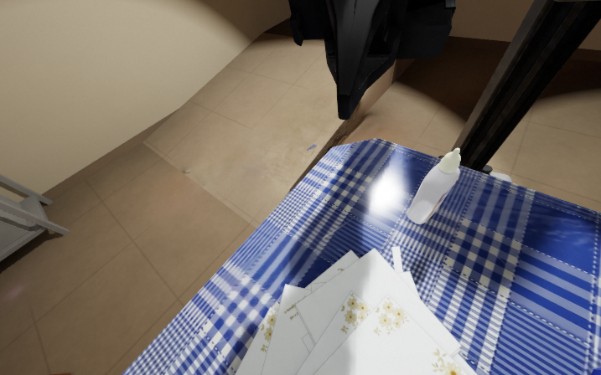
Of point (177, 218) and the printed sheet located at (374, 274), which has the smaller depth?
[A] the printed sheet located at (374, 274) [B] point (177, 218)
[A] the printed sheet located at (374, 274)
Measure the printed sheet located at (374, 274) to point (331, 33), straight line.
[A] 41 cm [B] 24 cm
[B] 24 cm
Tell me if point (186, 194) is farther away than point (313, 37).
[A] No [B] Yes
[B] Yes
which one closer to camera, point (234, 139) or point (217, 264)?
[A] point (234, 139) [B] point (217, 264)
[B] point (217, 264)
Depth to point (165, 192), please.
[A] 452 cm [B] 144 cm [C] 803 cm [D] 255 cm
[B] 144 cm
31 cm: is point (331, 33) farther than that from the camera?
[A] No [B] Yes
[A] No
